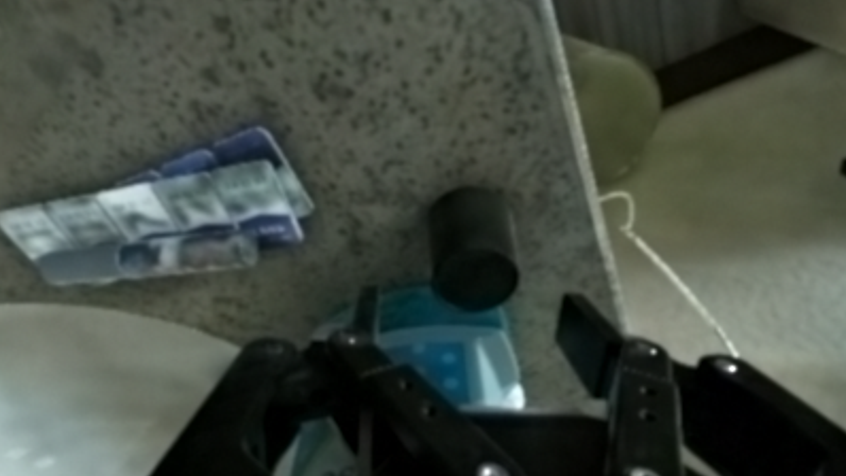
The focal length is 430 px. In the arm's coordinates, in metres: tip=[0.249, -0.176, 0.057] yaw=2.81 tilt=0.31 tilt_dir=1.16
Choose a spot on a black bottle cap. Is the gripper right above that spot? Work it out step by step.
Black bottle cap: pixel (455, 230)
Going straight down, the gripper lands at: (462, 272)
Gap right in the image ≈ -0.004 m
Gap up in the image ≈ 0.014 m
Image right, in the arm's axes = (cos(yaw), sin(yaw)) = (cos(2.81), sin(2.81)) = (-0.946, 0.326)
Image up, in the arm's axes = (-sin(yaw), cos(yaw)) = (-0.326, -0.946)
Move = gap right · image right + gap up · image up = -0.004 · (-0.946, 0.326) + 0.014 · (-0.326, -0.946) = (-0.001, -0.015) m
New position = tip + move = (0.249, -0.176) + (-0.001, -0.015) = (0.248, -0.191) m
Distance to move = √((-0.001)² + (-0.015)²) = 0.015 m
Lined up (within 0.02 m)? 0.015 < 0.02, so yes
